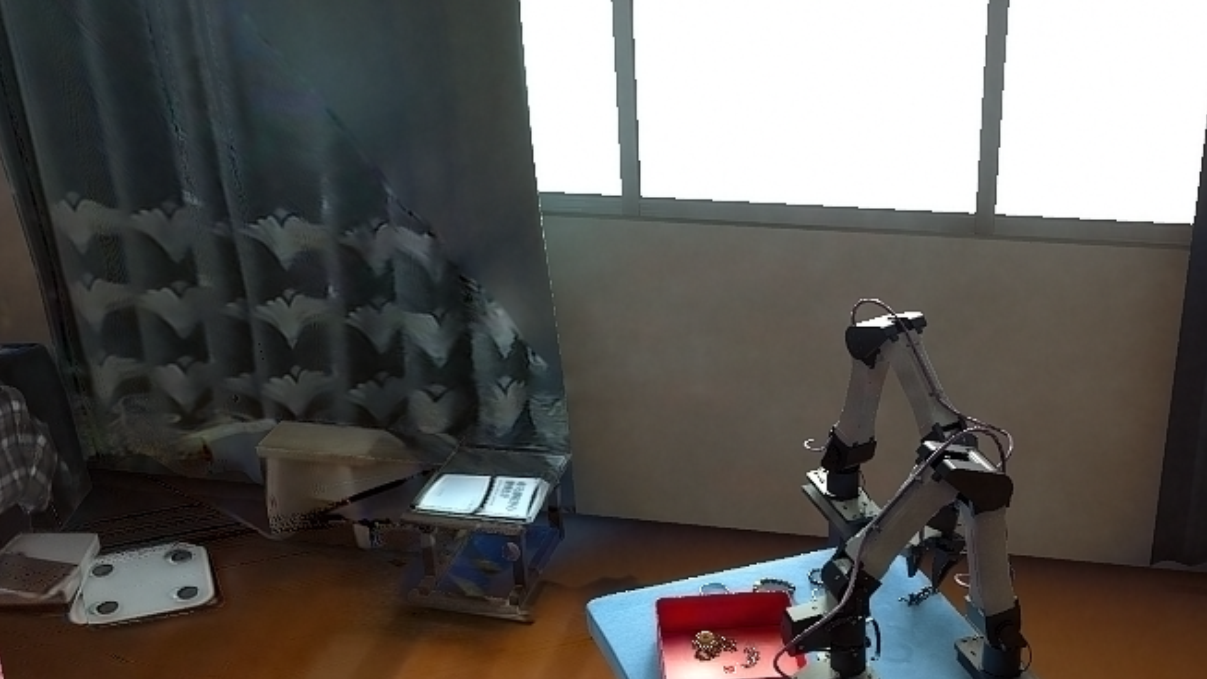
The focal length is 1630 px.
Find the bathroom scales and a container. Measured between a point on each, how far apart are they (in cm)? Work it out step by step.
Bathroom scales: at (185, 596), depth: about 391.0 cm
Container: at (338, 495), depth: about 406.2 cm
Difference across the image: about 41.4 cm
Depth difference = 406.2 - 391.0 = 15.2 cm
Straight-line distance = sqrt(difference across the image^2 + depth difference^2) = sqrt(41.4^2 + 15.2^2) = 44.1 cm
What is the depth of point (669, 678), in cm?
271.9
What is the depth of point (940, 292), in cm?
371.9
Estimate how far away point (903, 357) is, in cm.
280.7
